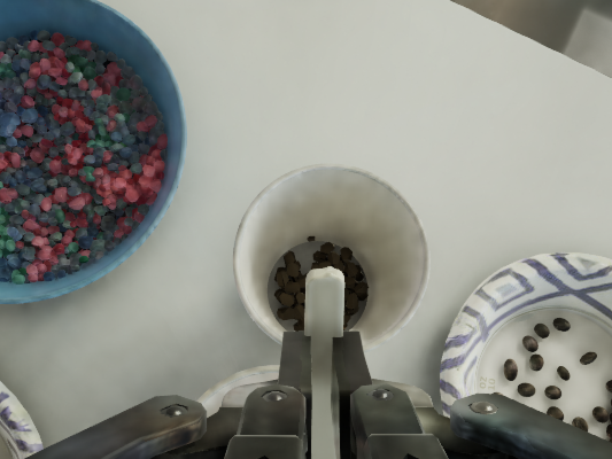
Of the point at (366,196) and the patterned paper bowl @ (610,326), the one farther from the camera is the patterned paper bowl @ (610,326).
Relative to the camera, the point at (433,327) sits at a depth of 43cm.
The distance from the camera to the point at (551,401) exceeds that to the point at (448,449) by 29cm.
